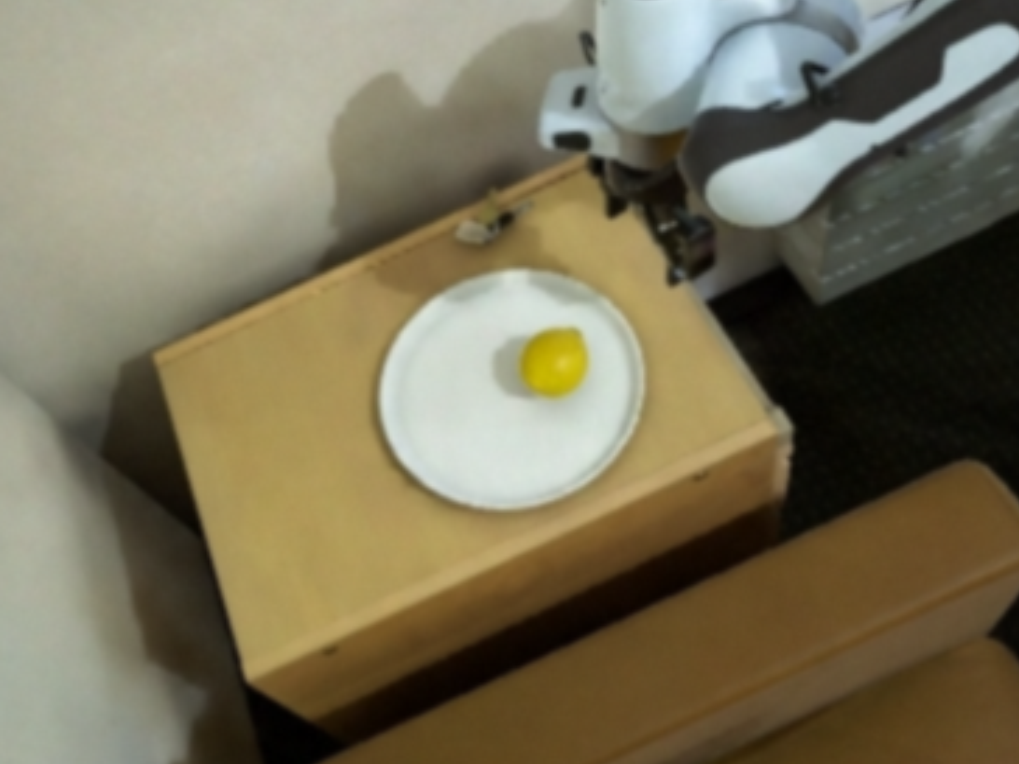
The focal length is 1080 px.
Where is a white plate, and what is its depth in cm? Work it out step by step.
Pixel: (513, 440)
Opposite edges: (380, 388), (643, 388)
Size in pixels = 643 - 380 = 263 px
True size ≈ 26.2 cm
Distance = focal length × true size / size in pixels = 1080 × 26.2 / 263 = 107.6 cm
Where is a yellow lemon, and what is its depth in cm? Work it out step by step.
Pixel: (550, 365)
Opposite edges: (552, 327), (552, 397)
Size in pixels = 397 - 327 = 70 px
True size ≈ 6.7 cm
Distance = focal length × true size / size in pixels = 1080 × 6.7 / 70 = 103.4 cm
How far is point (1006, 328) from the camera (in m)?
1.741
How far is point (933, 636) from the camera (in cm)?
104.4
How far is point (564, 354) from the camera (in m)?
1.011
